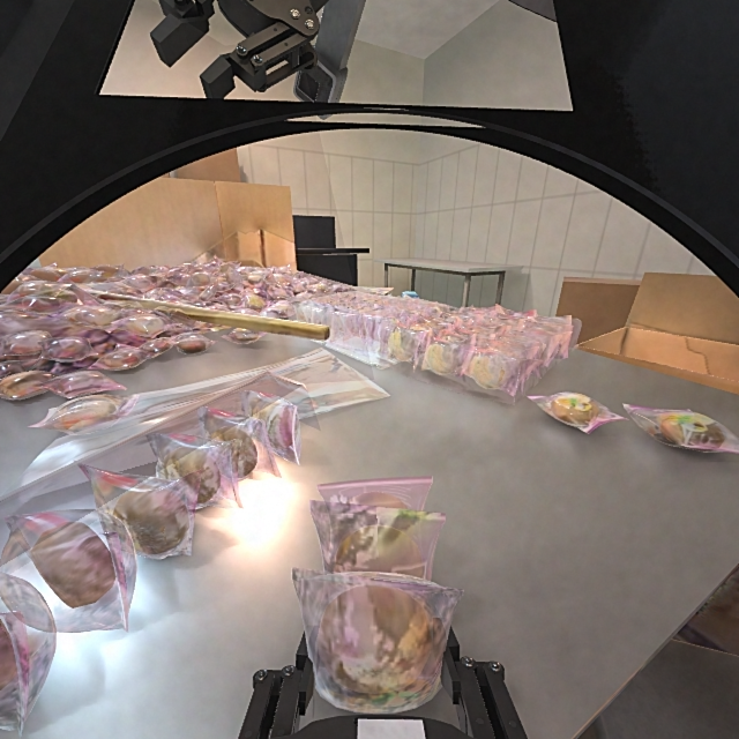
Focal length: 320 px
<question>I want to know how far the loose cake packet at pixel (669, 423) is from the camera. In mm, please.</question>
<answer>363 mm</answer>
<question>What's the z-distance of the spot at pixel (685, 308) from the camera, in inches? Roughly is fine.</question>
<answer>34 in</answer>
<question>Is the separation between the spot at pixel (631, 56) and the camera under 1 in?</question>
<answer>yes</answer>
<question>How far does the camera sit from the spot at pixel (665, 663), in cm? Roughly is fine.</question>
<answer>46 cm</answer>
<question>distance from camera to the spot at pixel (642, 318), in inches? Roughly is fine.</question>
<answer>36 in</answer>
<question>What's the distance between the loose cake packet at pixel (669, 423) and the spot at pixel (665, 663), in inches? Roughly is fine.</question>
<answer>15 in</answer>
